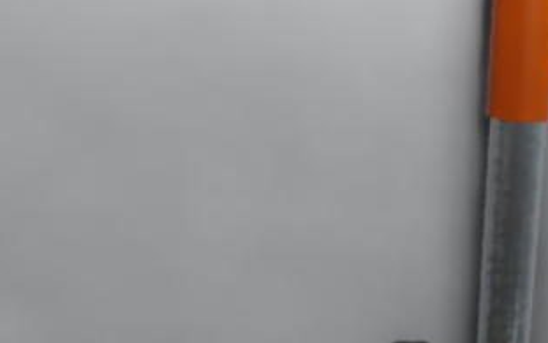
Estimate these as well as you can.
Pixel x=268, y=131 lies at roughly 8 inches from the camera.
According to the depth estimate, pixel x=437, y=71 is 8 inches from the camera.
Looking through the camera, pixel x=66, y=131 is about 8 inches away.
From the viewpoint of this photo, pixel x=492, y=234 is 8 inches away.
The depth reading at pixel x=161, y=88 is 8 inches.
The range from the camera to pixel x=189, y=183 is 8 inches.
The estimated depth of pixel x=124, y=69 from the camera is 8 inches.
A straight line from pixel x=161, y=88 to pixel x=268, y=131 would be 1 inch long.
